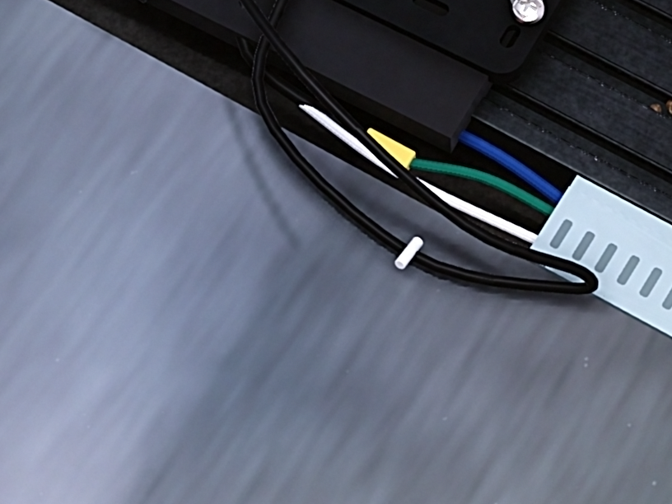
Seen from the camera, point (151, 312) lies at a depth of 1.02 m.
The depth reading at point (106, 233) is 1.03 m.
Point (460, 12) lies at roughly 1.05 m from the camera.
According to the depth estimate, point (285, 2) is 1.05 m from the camera.
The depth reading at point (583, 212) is 1.03 m.
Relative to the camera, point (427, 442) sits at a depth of 0.99 m.
